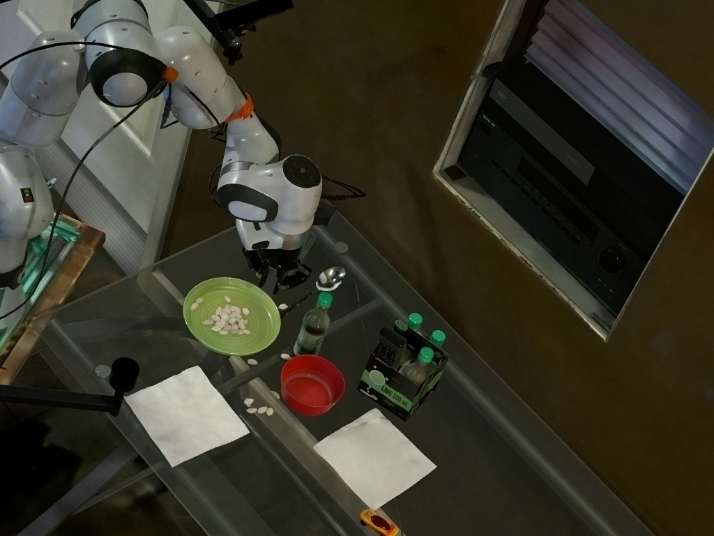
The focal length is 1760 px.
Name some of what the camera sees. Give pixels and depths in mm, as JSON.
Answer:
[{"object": "bottle", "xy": [307, 338], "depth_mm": 3251}, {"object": "silver spoon", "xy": [324, 278], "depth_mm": 3441}, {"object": "red bowl", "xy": [309, 380], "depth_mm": 3267}, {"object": "white paper napkin", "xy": [180, 423], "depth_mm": 3127}, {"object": "green plate", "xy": [228, 344], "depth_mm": 3273}]

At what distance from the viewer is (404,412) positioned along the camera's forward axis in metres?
3.25

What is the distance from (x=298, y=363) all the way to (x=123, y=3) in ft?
2.63

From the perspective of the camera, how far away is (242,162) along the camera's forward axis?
3036 millimetres

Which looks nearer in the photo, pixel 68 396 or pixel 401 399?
pixel 68 396

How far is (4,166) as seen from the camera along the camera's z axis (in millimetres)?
2884

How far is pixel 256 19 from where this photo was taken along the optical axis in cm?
314.0

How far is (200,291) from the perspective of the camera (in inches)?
131.26

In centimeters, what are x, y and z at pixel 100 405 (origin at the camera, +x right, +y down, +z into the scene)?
(-37.3, 19.9, 254.7)

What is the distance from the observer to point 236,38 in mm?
3211

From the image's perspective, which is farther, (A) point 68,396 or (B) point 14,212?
(B) point 14,212

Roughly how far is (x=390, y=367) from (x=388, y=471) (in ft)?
0.62

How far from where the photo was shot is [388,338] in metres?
3.14

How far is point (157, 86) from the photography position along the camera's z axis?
272.7 cm

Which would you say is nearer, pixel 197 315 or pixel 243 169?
pixel 243 169

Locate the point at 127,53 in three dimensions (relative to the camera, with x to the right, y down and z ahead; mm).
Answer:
(-353, -330, 2706)

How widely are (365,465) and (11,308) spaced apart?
695mm

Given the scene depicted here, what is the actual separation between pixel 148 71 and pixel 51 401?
0.54 m
